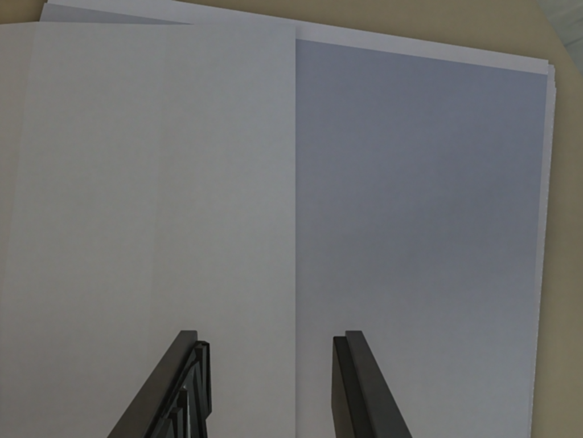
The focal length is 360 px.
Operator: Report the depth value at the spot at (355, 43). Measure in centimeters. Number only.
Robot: 14.8
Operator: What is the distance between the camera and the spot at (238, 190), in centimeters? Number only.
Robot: 13.5
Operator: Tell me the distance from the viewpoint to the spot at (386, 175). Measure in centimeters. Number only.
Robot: 13.8
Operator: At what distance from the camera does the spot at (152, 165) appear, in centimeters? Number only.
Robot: 13.7
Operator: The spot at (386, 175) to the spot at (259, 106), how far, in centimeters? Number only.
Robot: 5.6
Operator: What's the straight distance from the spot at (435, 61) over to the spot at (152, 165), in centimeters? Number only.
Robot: 12.1
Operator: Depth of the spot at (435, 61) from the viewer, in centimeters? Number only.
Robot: 14.6
